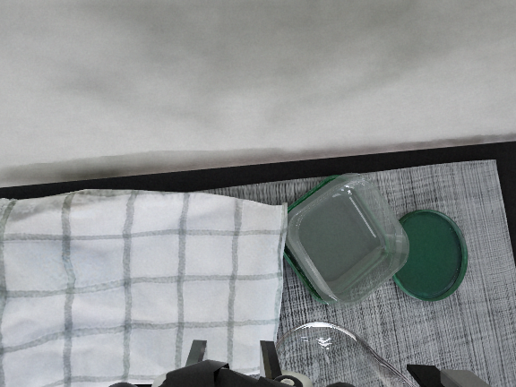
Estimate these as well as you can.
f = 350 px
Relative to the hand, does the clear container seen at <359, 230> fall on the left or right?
right
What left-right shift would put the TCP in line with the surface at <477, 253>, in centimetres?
24.0 right
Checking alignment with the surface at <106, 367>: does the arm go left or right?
left
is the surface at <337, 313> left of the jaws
no
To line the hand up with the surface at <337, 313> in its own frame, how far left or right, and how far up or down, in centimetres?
8.9 right; 2.2 down
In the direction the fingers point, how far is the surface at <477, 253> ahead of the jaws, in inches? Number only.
6.5
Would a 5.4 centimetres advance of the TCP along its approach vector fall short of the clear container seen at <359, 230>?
yes
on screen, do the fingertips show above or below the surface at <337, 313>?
below
